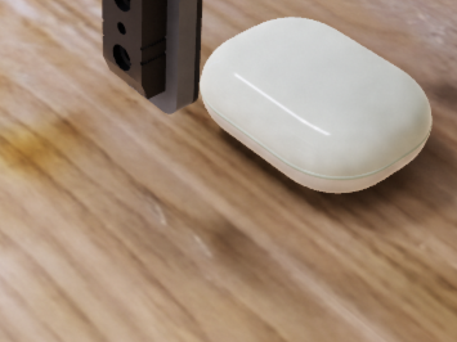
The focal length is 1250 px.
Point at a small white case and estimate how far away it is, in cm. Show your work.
Location: (294, 85)
Opposite edges: (219, 46), (409, 162)
Size in the image = √((409 - 219)² + (162 - 46)²) = 223 px
True size ≈ 5.9 cm
Depth = focal length × true size / size in the image = 1250 × 5.9 / 223 = 33.1 cm
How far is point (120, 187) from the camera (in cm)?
31.6
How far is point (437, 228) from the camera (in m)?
0.307
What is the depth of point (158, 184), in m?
0.318
